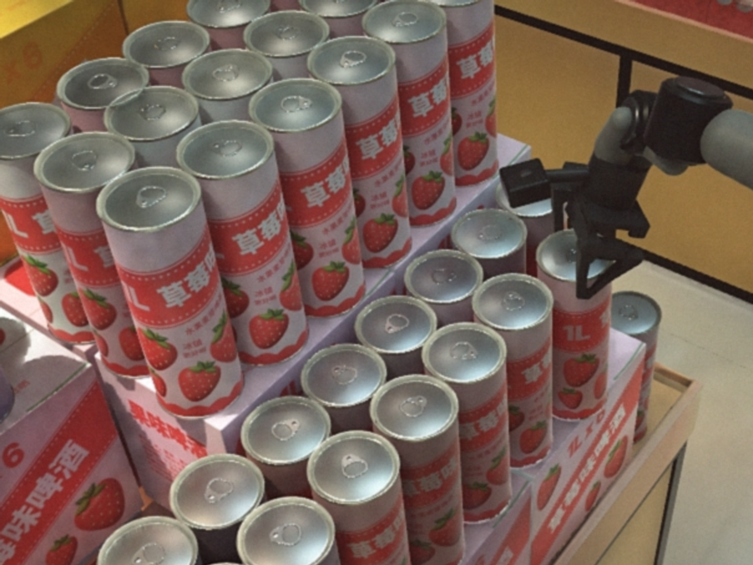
Determine the physical width of the red can at [172, 291]. Answer in a sentence.
Answer: Side to side, the width of the red can at [172, 291] is about 7.7 cm.
Please report the distance between the lens and the red can at [172, 291]. Answer in a sentence.
Answer: The camera's distance to the red can at [172, 291] comes out to 89.5 cm.
Need to know how long the red can at [172, 291] is before moving on. Answer in a sentence.
Answer: Physically, the red can at [172, 291] is about 23.0 cm in length.
